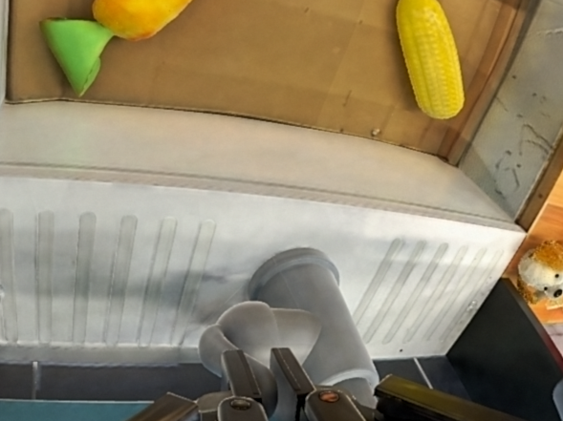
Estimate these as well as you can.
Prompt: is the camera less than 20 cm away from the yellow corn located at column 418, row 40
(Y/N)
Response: N

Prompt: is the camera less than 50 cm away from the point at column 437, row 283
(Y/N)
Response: Y

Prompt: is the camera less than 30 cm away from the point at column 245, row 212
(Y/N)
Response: Y

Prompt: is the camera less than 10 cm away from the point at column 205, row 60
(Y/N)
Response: N

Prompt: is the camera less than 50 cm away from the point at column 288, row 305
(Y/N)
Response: Y

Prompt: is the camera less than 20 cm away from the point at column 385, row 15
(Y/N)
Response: N

